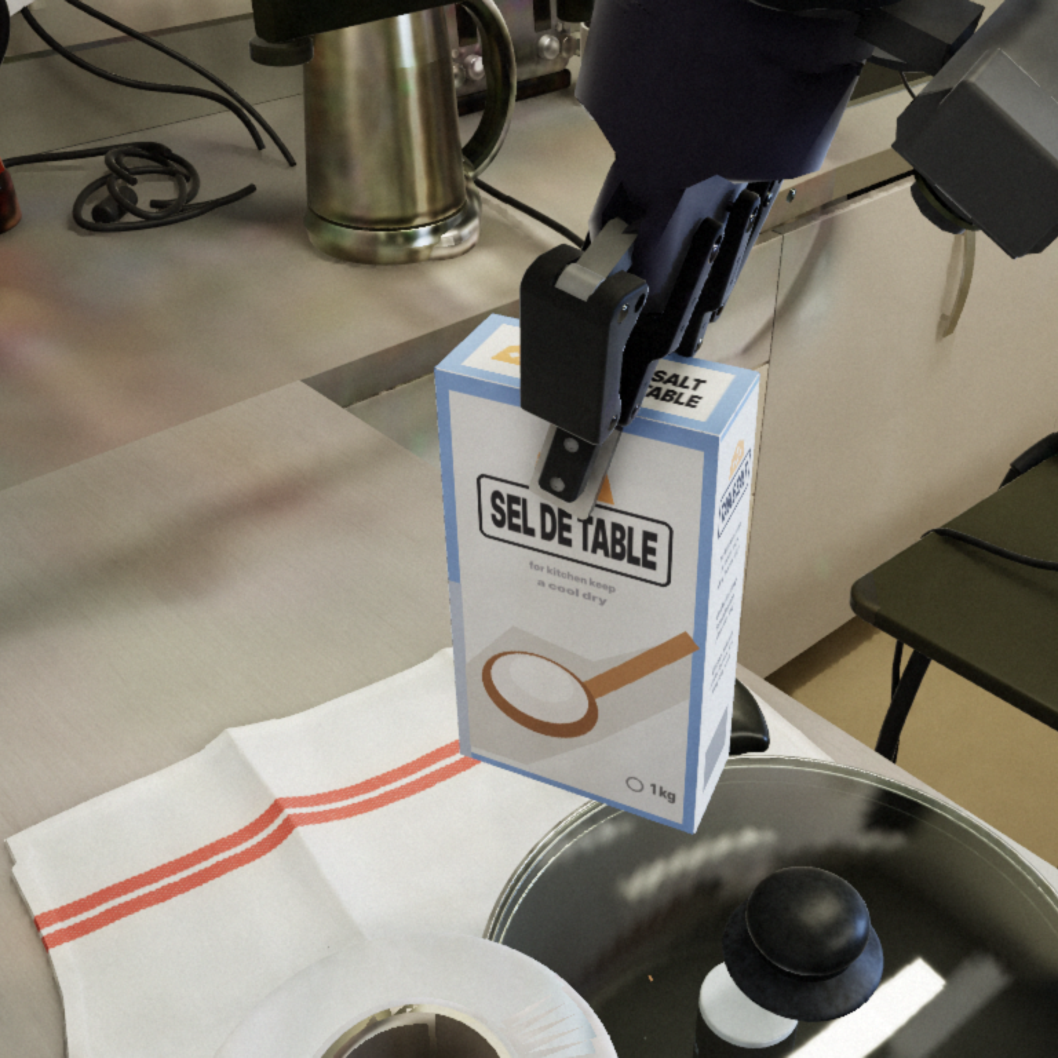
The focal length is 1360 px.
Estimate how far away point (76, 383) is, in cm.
108.2
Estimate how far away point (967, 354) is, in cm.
201.1
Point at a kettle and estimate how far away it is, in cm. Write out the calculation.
Position in the image: (385, 190)
Edge pixels: (304, 132), (506, 132)
Size in pixels = 506 - 304 = 202 px
Actual size ≈ 19.2 cm
Distance from the camera = focal length × actual size / size in pixels = 1360 × 19.2 / 202 = 129.3 cm
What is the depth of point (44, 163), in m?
1.461
